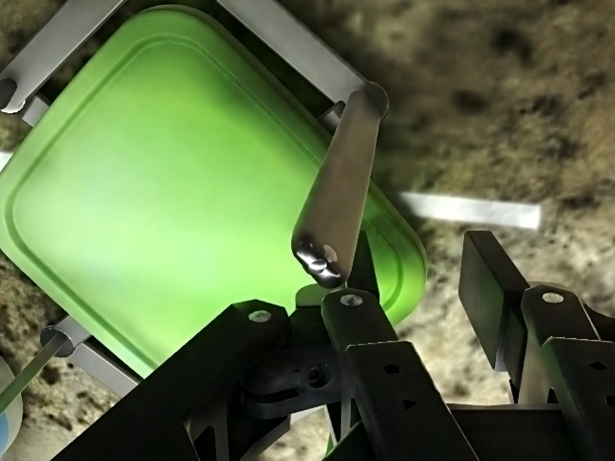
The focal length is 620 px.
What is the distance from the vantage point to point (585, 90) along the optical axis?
0.527 feet

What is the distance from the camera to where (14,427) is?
229 millimetres

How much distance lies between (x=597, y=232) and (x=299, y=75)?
0.095m

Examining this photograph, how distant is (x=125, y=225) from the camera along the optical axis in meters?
0.183

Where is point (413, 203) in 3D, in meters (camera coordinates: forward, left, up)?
(0.181, -0.031, 0.008)

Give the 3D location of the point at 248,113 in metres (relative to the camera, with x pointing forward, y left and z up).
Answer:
(0.163, 0.016, 0.031)

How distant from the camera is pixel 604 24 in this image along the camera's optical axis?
153 mm

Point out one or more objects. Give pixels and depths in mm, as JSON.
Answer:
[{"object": "metal dish rack", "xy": [355, 120], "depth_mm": 136}]

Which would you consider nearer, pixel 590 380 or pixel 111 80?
pixel 590 380

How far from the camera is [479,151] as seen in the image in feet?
0.562

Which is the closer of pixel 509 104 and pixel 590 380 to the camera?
pixel 590 380

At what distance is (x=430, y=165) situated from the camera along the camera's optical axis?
6.91 inches

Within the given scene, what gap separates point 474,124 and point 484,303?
5.1 centimetres

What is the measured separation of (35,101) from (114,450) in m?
0.124

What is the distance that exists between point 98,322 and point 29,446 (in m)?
0.089

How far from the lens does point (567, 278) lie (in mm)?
183

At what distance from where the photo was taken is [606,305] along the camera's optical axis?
184mm

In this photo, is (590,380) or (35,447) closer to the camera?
(590,380)
